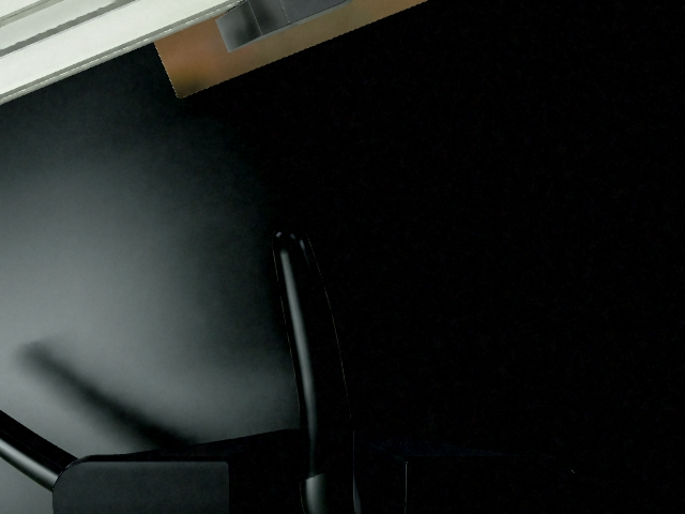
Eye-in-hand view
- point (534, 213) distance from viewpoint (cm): 18.9
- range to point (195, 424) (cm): 20.6
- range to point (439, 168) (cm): 18.6
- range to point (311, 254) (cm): 17.5
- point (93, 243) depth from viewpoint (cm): 19.2
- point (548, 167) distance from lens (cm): 18.5
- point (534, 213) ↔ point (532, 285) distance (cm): 1.9
